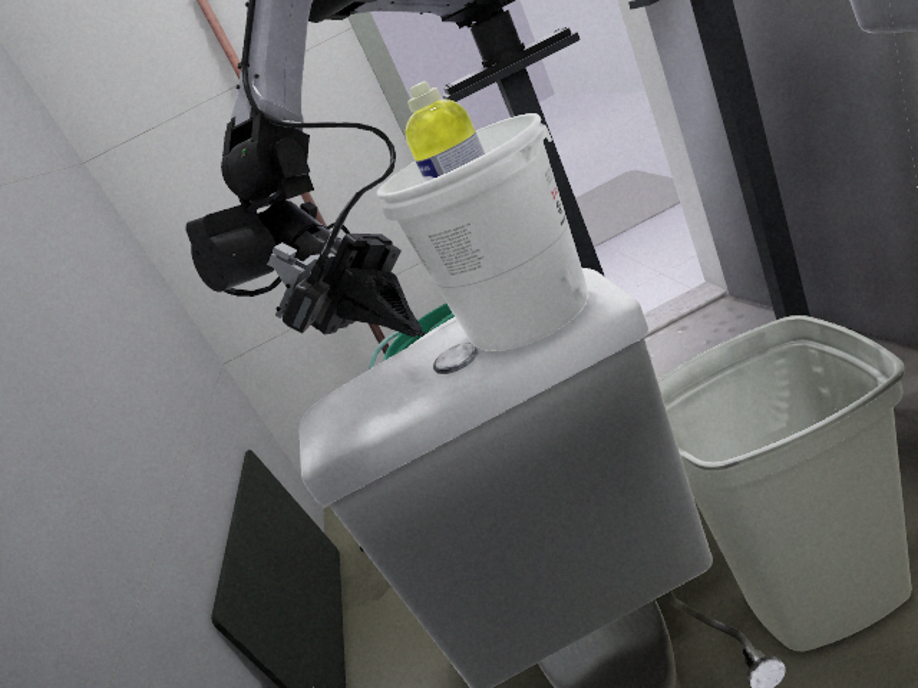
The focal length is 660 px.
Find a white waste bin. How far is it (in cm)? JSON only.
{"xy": [834, 556], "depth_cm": 93.7}
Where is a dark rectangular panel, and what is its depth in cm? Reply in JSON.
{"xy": [286, 594], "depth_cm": 137.6}
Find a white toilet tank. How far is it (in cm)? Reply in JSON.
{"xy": [530, 459], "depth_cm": 64.2}
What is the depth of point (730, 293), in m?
2.030
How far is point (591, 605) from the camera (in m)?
0.736
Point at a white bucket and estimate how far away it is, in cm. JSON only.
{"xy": [517, 295], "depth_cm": 58.4}
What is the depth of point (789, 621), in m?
0.998
